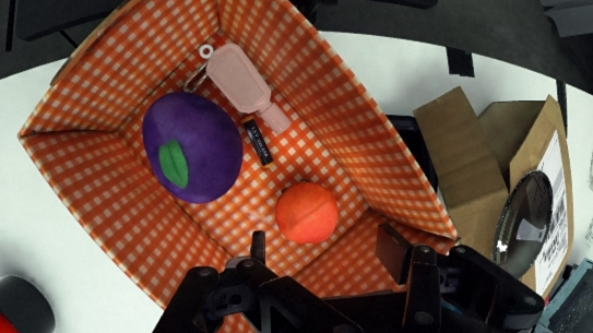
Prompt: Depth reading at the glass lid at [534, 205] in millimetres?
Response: Depth: 175 millimetres.

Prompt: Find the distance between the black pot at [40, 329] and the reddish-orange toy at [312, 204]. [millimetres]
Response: Looks like 349 millimetres.

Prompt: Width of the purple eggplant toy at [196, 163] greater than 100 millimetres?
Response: Nope

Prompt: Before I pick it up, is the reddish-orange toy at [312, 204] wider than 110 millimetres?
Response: Nope

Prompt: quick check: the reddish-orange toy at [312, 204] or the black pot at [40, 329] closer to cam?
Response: The closer one is the reddish-orange toy.

